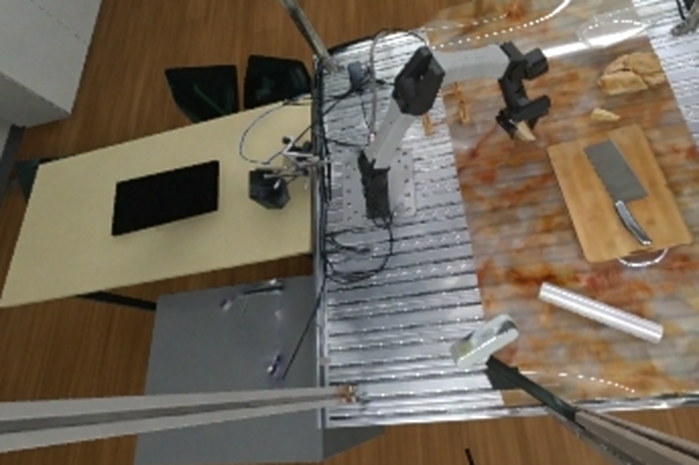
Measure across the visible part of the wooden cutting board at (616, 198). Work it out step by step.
Actual size ≈ 24.6 cm
Edges: (569, 216), (666, 181)
Size in pixels = sqrt((666 - 569)^2 + (216 - 181)^2) = 103 px
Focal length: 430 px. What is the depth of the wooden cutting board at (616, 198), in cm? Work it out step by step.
Depth = focal length * actual size / size in pixels = 430 * 24.6 / 103 = 102.7 cm
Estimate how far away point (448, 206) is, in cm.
120.1
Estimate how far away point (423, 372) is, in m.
1.058
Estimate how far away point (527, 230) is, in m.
1.118
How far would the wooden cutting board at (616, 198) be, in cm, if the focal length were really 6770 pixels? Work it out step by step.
Depth = focal length * actual size / size in pixels = 6770 * 24.6 / 103 = 1616.9 cm
